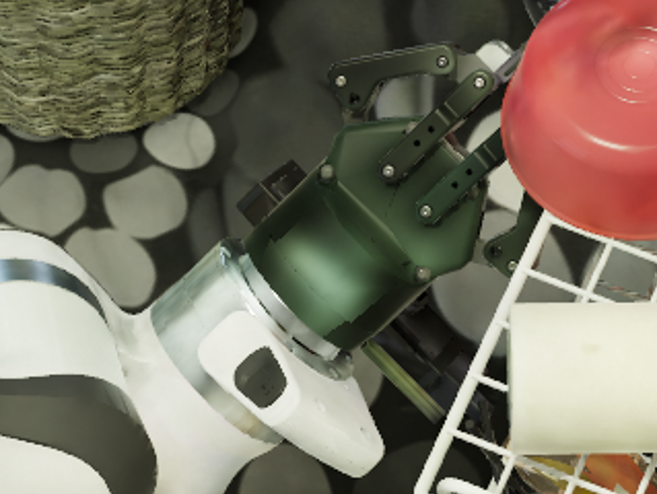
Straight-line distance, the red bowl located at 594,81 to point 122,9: 0.4 meters.
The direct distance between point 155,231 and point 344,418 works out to 0.4 meters.
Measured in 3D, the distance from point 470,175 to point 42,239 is 0.2 meters.
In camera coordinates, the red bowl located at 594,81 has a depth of 1.2 meters.
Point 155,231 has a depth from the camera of 1.6 meters.
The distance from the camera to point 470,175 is 1.3 meters.
